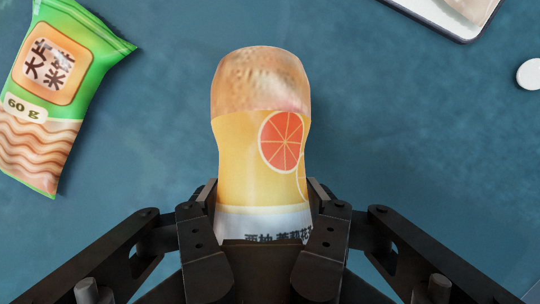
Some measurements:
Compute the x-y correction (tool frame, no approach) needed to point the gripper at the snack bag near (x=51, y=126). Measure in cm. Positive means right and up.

-20.4, +3.7

